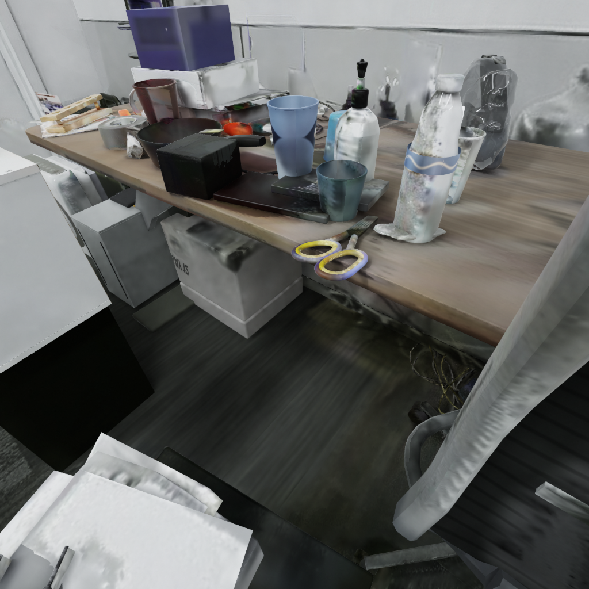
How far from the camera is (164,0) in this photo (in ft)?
3.894

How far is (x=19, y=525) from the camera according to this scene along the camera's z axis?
31.6 centimetres

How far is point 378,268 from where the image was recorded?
44.5 cm

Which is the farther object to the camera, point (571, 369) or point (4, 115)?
point (4, 115)

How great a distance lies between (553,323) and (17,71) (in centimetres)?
221.7

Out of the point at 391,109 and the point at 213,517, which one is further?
the point at 391,109

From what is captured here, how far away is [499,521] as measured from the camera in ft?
1.244

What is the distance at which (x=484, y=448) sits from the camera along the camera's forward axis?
0.990ft

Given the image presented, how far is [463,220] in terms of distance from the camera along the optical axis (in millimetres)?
526

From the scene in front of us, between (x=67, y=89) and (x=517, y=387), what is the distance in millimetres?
2222

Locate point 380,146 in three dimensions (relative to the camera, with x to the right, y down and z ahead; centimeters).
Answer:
(19.5, -33.6, 77.7)

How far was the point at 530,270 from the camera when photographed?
1.416 ft

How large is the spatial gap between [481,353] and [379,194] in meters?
0.879

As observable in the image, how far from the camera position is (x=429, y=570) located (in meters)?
0.816

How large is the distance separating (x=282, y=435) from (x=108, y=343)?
23.05 inches

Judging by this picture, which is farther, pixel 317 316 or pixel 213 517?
pixel 317 316

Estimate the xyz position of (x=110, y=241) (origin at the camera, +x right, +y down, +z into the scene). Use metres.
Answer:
(-0.701, -0.203, 1.305)
